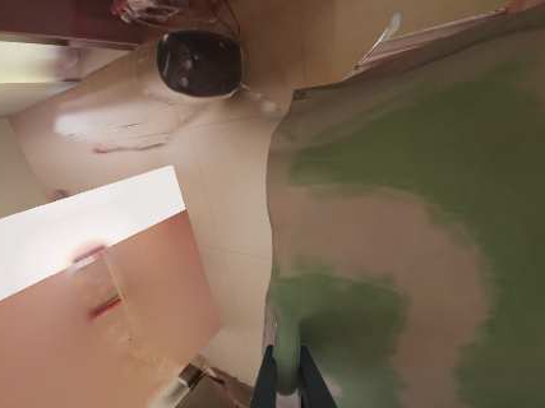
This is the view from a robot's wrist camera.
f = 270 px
The estimated depth of the black appliance at x=185, y=61 from the camera is 38.6 in.
For the spot at x=375, y=91 versus the spot at x=535, y=367, closer to the camera is the spot at x=375, y=91.
From where the picture was taken, the spot at x=403, y=133 is about 2.9 in away.
